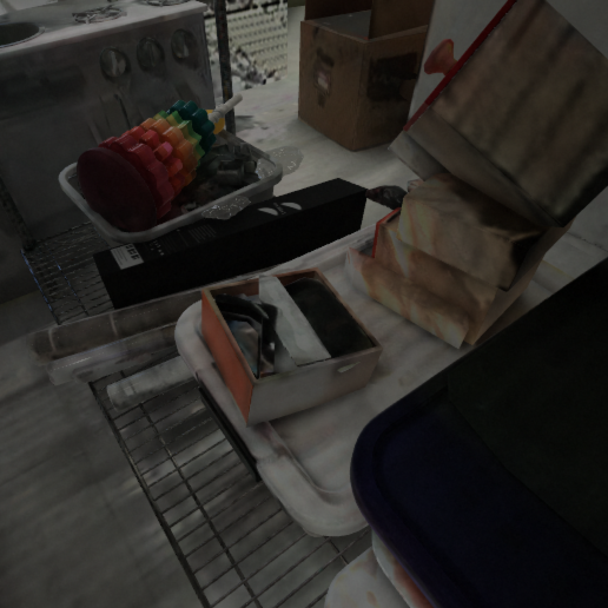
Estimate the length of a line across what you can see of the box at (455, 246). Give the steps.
Actual size ≈ 15.0 cm
Endpoints: (426, 330), (476, 188)
Apparent size = √((476 - 426)² + (330 - 188)²) = 151 px
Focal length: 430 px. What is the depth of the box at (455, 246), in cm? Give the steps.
Distance from the camera = focal length × actual size / apparent size = 430 × 15.0 / 151 = 42.7 cm
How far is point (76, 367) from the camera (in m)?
0.626
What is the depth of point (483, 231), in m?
0.367
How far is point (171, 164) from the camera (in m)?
0.705
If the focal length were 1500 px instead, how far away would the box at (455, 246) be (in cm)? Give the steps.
Distance from the camera = focal length × actual size / apparent size = 1500 × 15.0 / 151 = 149.0 cm
